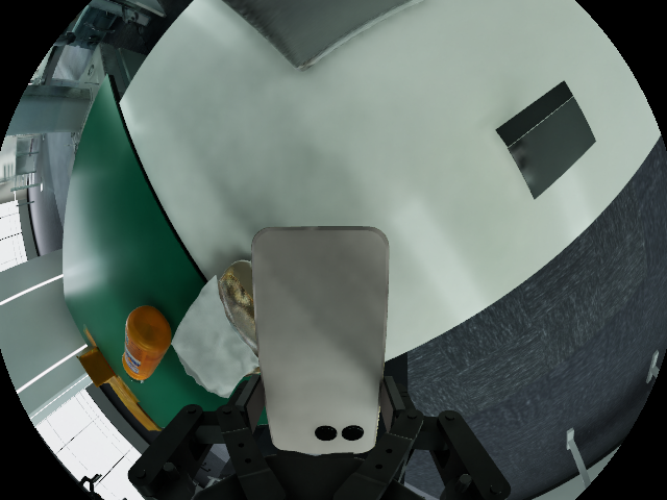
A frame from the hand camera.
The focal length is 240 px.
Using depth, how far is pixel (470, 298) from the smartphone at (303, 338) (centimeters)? The real-world distance between pixel (470, 298) and the smartphone at (303, 338) is approximately 17.7 centimetres.
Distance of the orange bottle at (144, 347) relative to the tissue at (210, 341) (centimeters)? The direct distance between the tissue at (210, 341) and the orange bottle at (144, 347) works out to 15.1 centimetres.
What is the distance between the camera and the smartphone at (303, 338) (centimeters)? The range from the camera to the smartphone at (303, 338) is 12.6 centimetres.
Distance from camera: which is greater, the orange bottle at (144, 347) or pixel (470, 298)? Depth comparison of the orange bottle at (144, 347) and pixel (470, 298): the farther is the orange bottle at (144, 347).
